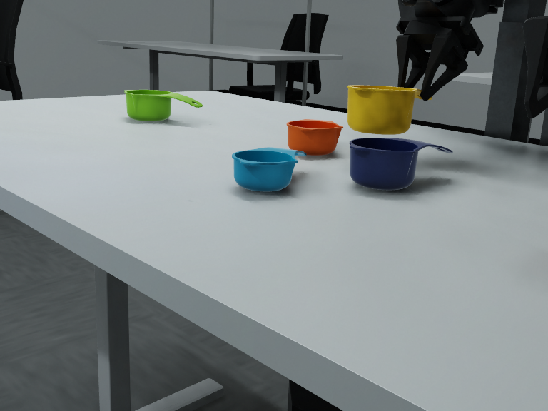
Q: How do the orange measuring cup at pixel <321, 134> and the dark blue measuring cup at pixel <374, 156> compare, which is closer to the camera?
A: the dark blue measuring cup
Q: Say which is nearer to the lens: the yellow measuring cup at pixel <389, 112> or the light blue measuring cup at pixel <257, 173>.
A: the light blue measuring cup
Q: Tell me how far into the scene the green measuring cup at pixel <148, 102> sits, measured from the camera.
A: 1.034 m
Q: State how much farther from the camera the surface at <409, 210> is than the surface at <217, 278>.
A: 0.179 m
Q: What's the camera depth reading for the surface at <435, 337>?
A: 0.355 m
